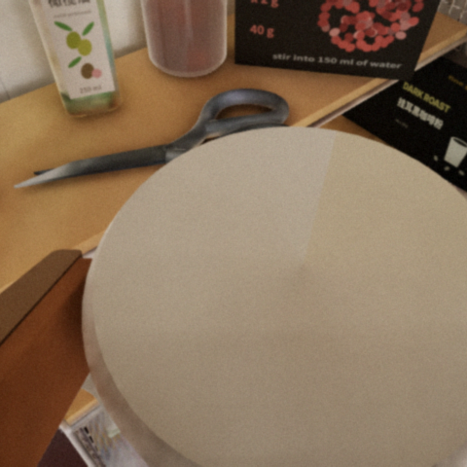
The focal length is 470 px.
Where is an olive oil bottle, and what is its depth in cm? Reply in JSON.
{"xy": [58, 26], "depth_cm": 28.7}
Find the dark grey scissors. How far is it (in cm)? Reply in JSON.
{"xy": [275, 117], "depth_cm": 34.0}
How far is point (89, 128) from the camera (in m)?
0.337
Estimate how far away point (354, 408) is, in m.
0.045
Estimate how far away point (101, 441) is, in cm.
46.4
